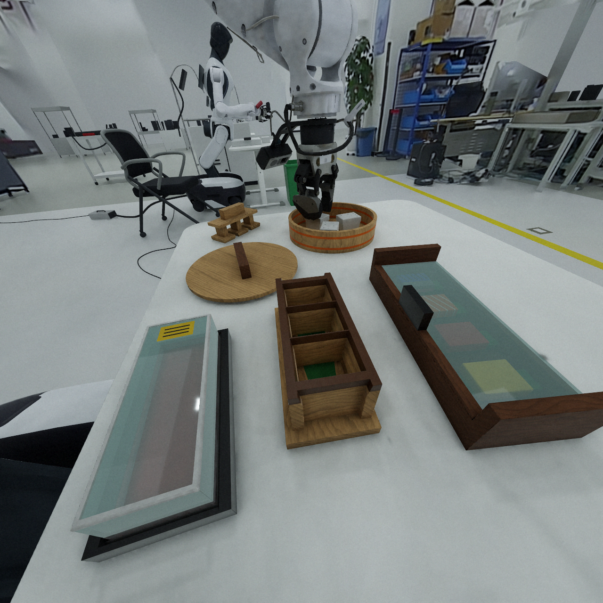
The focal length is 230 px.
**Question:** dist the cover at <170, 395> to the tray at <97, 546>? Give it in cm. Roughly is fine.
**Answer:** 8

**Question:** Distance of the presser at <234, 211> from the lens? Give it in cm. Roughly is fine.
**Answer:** 47

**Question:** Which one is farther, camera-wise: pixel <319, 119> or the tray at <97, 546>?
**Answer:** pixel <319, 119>

